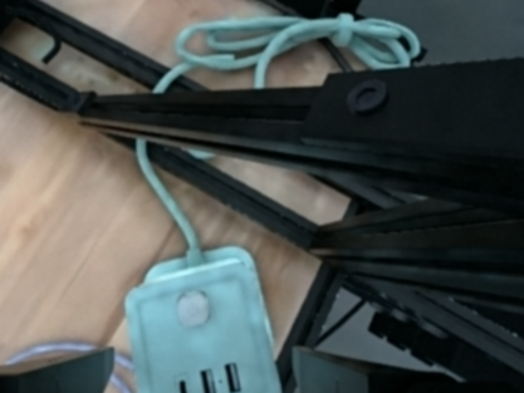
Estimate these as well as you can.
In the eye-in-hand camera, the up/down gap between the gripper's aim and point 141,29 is 224 millimeters up.
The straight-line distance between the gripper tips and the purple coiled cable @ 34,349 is 147 millimeters.
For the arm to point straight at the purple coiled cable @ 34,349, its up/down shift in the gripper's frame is 34 millimeters down.
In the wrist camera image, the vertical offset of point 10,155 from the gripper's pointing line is 105 millimeters up.
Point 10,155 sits 283 millimeters from the camera.
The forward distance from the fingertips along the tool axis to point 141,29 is 133 millimeters.
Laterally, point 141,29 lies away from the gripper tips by 65 millimeters left.
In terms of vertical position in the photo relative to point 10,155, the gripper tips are further down.
